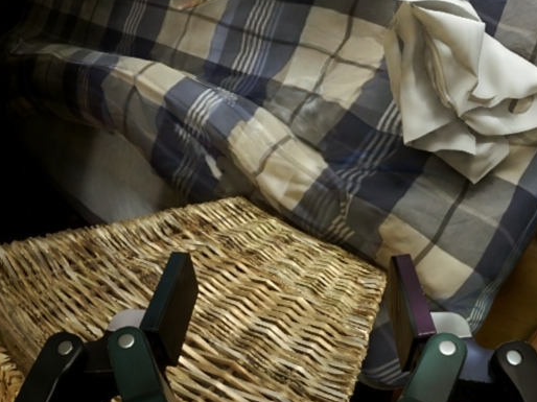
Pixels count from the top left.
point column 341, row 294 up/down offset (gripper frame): down 11 inches
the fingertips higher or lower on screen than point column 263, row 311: higher
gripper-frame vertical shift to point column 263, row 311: down 9 inches
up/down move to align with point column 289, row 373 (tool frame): down 9 inches
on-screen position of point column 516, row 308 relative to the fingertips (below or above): below
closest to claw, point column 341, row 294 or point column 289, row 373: point column 289, row 373
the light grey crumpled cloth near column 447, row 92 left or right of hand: right
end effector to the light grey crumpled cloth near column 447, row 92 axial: 14 inches
